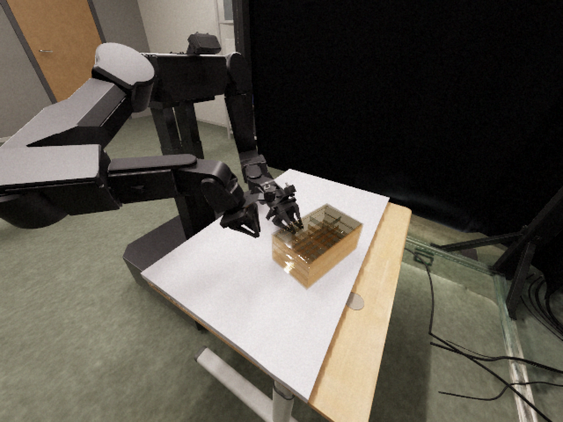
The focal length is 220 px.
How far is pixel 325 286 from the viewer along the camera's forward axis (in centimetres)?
58.0

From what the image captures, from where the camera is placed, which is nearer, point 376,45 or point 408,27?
point 408,27

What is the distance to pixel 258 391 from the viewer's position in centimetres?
84.3

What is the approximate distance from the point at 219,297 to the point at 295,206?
13.38 inches

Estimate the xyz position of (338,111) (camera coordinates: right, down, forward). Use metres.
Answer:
(0.413, -0.727, 1.611)

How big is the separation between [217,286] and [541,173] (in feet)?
5.65

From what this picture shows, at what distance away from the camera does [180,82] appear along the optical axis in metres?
0.65

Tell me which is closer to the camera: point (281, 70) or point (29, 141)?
point (29, 141)

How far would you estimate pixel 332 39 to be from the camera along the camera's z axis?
139.8 cm

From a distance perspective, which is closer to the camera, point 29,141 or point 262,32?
point 29,141

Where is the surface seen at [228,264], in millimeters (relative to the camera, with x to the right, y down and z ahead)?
(-151, 151, 629)

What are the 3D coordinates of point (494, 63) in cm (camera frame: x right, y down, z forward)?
(102.9, -71.1, 106.7)

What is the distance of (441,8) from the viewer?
1.09 m

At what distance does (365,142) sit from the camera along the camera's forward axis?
1.61m

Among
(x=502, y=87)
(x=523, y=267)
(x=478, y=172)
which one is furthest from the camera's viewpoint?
(x=478, y=172)

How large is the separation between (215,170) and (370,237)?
552 millimetres

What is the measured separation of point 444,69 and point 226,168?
4.553 ft

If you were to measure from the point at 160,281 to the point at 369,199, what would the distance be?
81.4cm

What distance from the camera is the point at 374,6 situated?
1208 mm

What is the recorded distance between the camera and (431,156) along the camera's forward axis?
4.608ft

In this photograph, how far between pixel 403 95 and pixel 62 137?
62.58 inches

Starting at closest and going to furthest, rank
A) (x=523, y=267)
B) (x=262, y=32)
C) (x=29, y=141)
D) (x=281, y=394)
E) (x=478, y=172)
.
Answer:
(x=29, y=141)
(x=281, y=394)
(x=523, y=267)
(x=478, y=172)
(x=262, y=32)

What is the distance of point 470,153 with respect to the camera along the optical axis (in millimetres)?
1302
